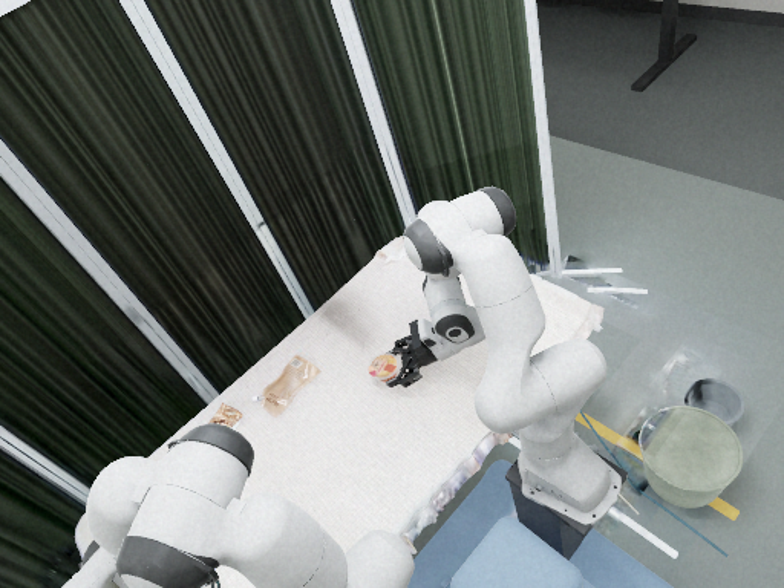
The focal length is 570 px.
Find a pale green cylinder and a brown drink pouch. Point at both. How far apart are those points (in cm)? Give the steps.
Pale green cylinder: at (688, 475), depth ≈ 173.5 cm
Brown drink pouch: at (303, 368), depth ≈ 165.7 cm
Difference in the image plane ≈ 120.3 cm
Depth difference = 173.5 - 165.7 = 7.8 cm
Total distance = sqrt(difference in the image plane^2 + depth difference^2) = sqrt(120.3^2 + 7.8^2) = 120.6 cm
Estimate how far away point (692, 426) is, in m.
1.827
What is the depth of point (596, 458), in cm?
120.6
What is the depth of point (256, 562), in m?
0.690
